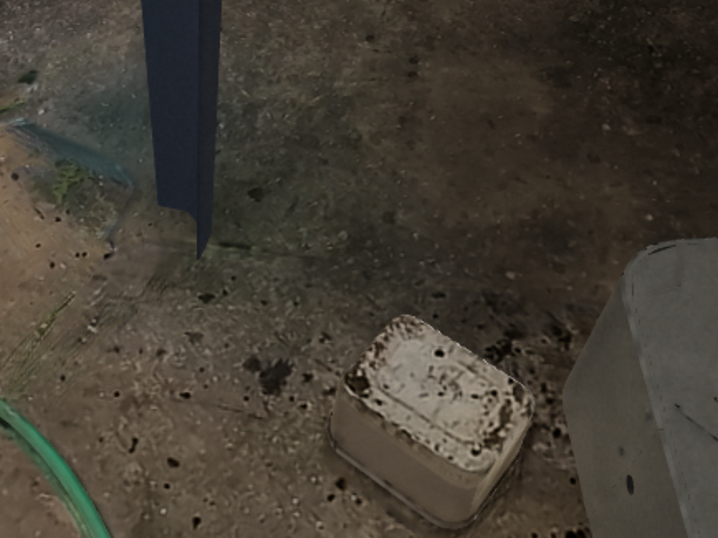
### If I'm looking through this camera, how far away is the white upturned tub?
Approximately 77.9 centimetres.

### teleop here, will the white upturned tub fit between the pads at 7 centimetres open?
No.

